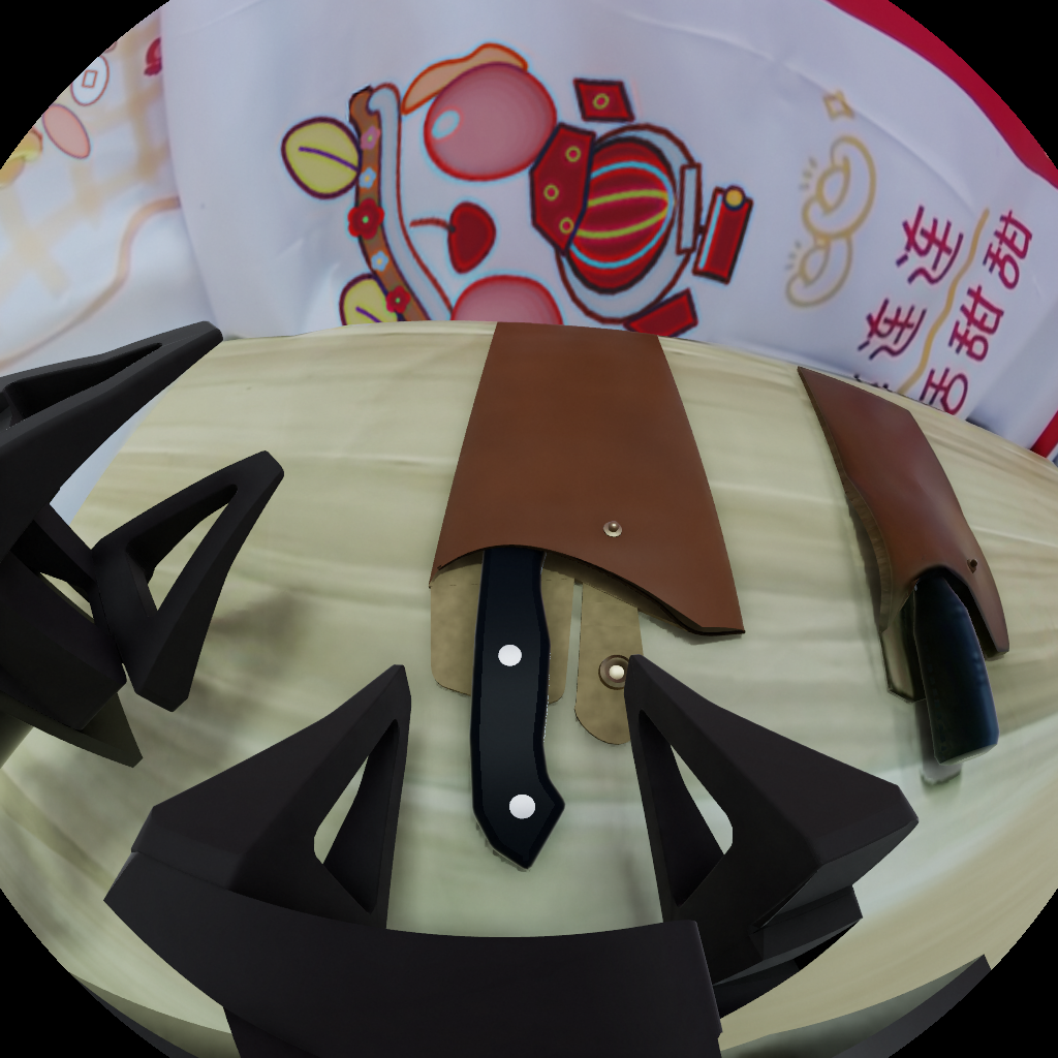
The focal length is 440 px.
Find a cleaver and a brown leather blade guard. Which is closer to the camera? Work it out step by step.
Cleaver: pixel (502, 685), depth ≈ 13.3 cm
Brown leather blade guard: pixel (534, 465), depth ≈ 19.0 cm
Compare the depths: 13.3 < 19.0
Closer: cleaver
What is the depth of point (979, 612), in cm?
13.4
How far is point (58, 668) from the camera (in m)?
0.055
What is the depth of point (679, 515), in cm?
17.6
